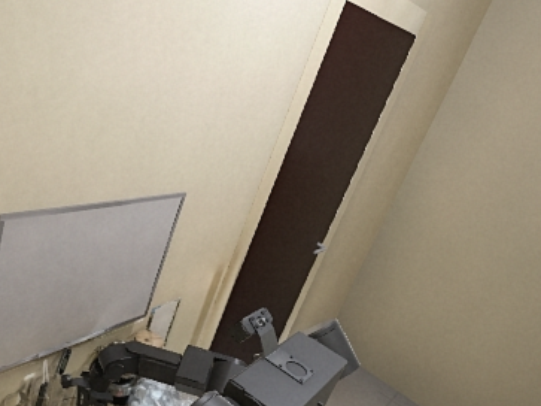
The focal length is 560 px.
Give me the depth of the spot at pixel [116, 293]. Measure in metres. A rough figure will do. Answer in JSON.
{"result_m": 1.6}
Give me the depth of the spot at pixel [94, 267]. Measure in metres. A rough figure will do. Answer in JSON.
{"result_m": 1.4}
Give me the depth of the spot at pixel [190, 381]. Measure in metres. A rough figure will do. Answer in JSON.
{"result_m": 1.3}
